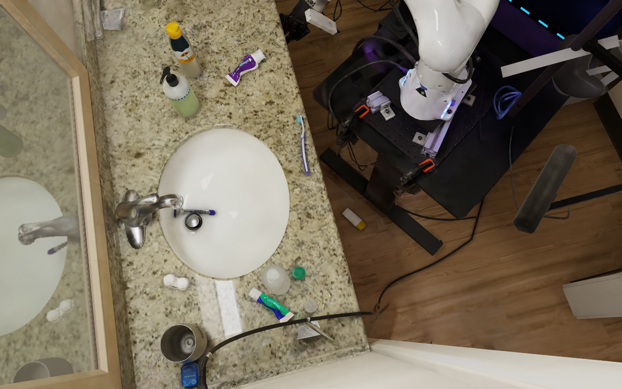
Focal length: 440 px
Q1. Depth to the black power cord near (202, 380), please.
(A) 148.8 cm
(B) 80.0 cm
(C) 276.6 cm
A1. (B)

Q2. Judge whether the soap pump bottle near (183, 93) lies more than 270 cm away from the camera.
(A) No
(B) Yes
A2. (A)

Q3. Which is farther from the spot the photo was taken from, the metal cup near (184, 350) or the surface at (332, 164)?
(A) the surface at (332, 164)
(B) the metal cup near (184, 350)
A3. (A)

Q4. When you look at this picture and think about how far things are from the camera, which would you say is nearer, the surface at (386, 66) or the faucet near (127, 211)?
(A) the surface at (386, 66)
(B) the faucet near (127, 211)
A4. (B)

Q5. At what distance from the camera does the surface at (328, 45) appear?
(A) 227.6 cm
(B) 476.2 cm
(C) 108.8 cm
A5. (A)

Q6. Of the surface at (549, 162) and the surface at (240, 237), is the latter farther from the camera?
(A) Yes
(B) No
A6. (A)

